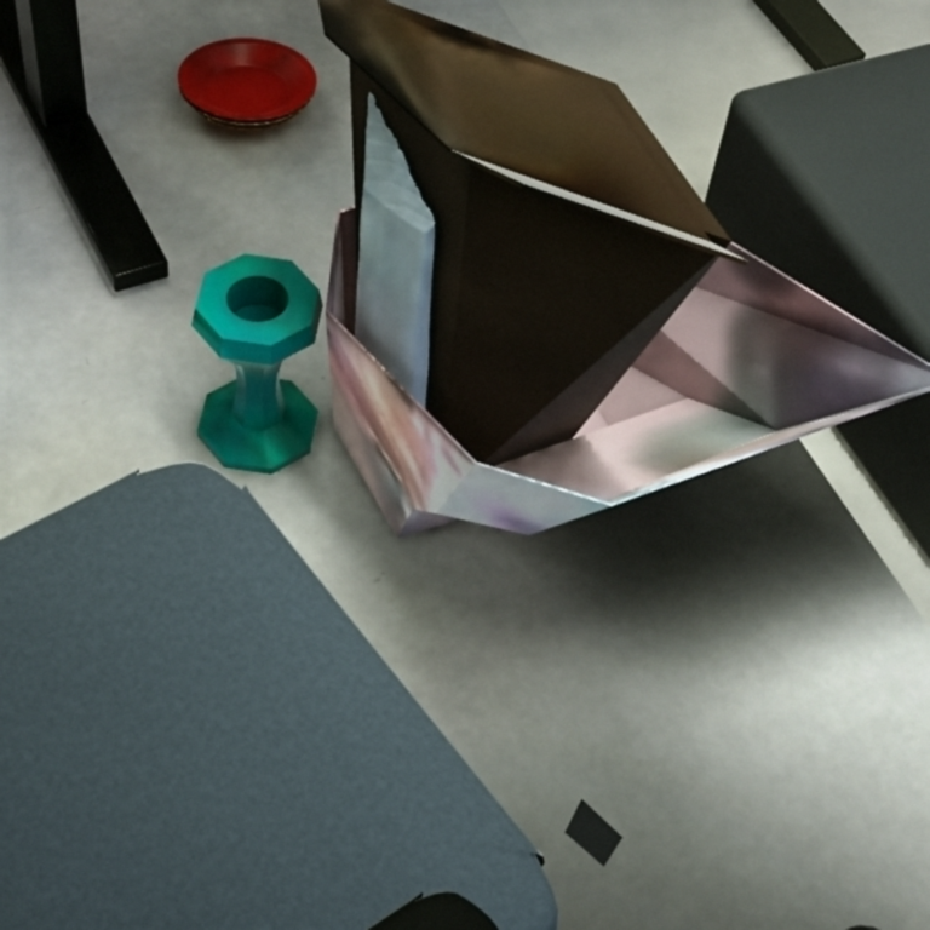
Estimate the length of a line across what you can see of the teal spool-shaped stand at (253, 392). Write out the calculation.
Actual size ≈ 24.3 cm
Opposite edges: (250, 470), (259, 255)
Size in the image = √((259 - 250)² + (470 - 255)²) = 215 px
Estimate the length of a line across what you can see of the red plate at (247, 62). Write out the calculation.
Actual size ≈ 17.6 cm
Opposite edges: (178, 78), (316, 78)
Size in the image = 316 - 178 = 138 px
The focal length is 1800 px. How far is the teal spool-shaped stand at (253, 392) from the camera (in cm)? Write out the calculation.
Depth = focal length × actual size / size in the image = 1800 × 24.3 / 215 = 203.4 cm
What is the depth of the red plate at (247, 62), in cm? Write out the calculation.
Depth = focal length × actual size / size in the image = 1800 × 17.6 / 138 = 229.6 cm
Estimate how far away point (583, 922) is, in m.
1.69
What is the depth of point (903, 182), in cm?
200.1
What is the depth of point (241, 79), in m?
2.33
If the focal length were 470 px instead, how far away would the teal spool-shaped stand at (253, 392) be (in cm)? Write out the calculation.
Depth = focal length × actual size / size in the image = 470 × 24.3 / 215 = 53.1 cm
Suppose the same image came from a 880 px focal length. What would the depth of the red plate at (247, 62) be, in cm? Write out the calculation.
Depth = focal length × actual size / size in the image = 880 × 17.6 / 138 = 112.2 cm
